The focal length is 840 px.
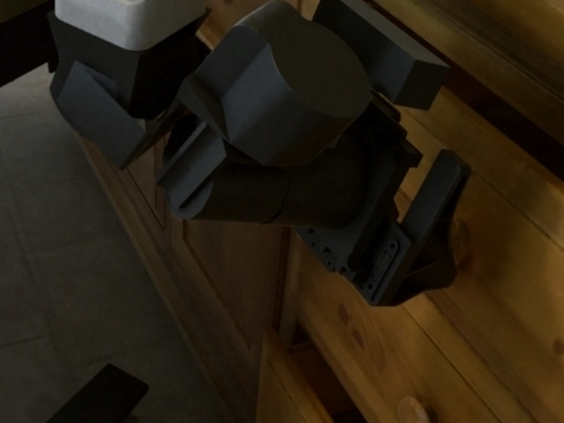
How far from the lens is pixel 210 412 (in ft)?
4.265

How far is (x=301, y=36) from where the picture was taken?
396 millimetres

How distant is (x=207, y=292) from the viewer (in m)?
1.279

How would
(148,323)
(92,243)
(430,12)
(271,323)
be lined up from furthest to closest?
1. (92,243)
2. (148,323)
3. (271,323)
4. (430,12)

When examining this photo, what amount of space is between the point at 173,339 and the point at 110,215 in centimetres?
37.1

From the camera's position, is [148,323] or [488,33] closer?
[488,33]

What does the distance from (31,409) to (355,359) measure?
0.662 m

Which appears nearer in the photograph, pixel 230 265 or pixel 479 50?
pixel 479 50

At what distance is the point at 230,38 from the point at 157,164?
982 mm

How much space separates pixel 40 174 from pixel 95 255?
0.297 m

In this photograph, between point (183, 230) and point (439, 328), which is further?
point (183, 230)

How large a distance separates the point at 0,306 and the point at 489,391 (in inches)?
40.67

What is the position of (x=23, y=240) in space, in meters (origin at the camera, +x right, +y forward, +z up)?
(-0.498, 1.592, -0.056)

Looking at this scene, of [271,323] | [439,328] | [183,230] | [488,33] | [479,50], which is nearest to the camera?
[488,33]

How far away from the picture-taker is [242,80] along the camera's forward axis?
39.6 cm

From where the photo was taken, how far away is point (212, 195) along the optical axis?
0.425 meters

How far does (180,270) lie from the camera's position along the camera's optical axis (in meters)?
1.389

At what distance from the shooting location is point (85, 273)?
1533 millimetres

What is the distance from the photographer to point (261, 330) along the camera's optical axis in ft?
3.606

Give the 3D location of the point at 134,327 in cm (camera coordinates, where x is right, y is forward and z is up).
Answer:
(-25.5, 143.4, -20.0)

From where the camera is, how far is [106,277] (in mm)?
1529

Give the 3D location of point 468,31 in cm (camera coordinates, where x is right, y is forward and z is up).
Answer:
(12.6, 57.6, 12.2)

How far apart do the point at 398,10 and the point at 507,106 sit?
25.4 centimetres
